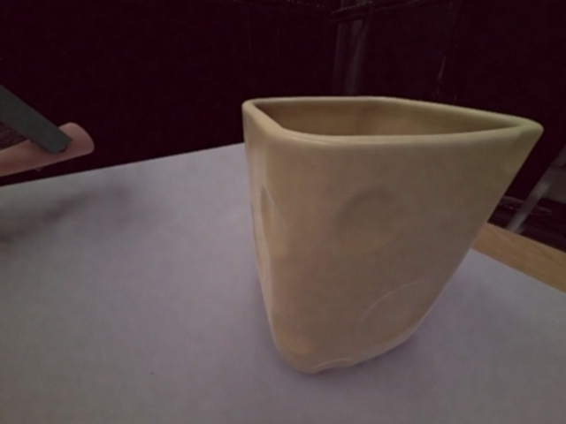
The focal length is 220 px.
Seen from the camera, the surface at (515, 334) lies at a depth of 0.120 m.
The beige ceramic cup at pixel (319, 169) sits 0.046 m from the camera.
The segment joining the beige ceramic cup at pixel (319, 169) and the pink hairbrush at pixel (25, 155) has a length of 0.272 m.
The vector from the surface at (53, 148) to the surface at (515, 334) has a length of 0.370 m.
In this image, the surface at (71, 177) is behind the surface at (463, 364) by roughly 0.191 m.
Relative to the surface at (497, 132), the surface at (53, 148) is further back by 0.146 m.
From where the picture was taken, the pink hairbrush at pixel (25, 155) is about 0.186 m away.
The range from the camera to the surface at (308, 210) is 0.052 m.
